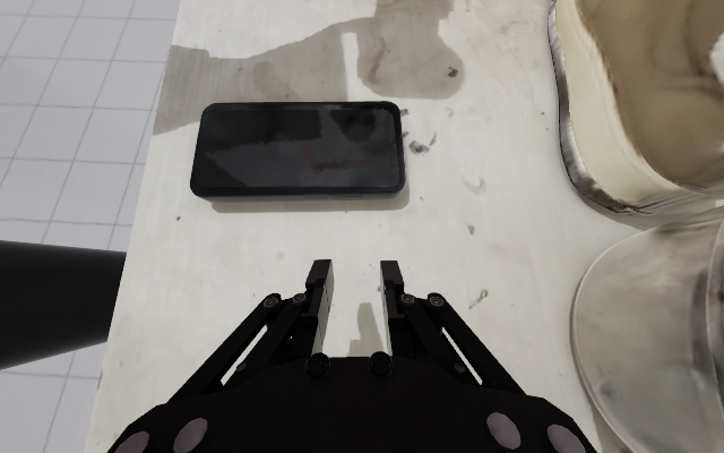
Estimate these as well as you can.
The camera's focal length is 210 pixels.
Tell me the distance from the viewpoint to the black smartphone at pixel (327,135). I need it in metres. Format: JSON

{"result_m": 0.166}

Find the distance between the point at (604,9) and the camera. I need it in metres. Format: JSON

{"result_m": 0.165}

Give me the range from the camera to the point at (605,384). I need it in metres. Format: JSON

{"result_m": 0.122}

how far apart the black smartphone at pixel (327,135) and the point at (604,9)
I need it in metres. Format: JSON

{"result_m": 0.239}

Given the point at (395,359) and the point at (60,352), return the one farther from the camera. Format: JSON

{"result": "point at (60,352)"}

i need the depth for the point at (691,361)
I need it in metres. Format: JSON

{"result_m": 0.086}

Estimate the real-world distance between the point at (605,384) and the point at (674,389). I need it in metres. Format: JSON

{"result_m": 0.039}

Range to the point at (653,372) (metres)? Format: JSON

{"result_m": 0.098}

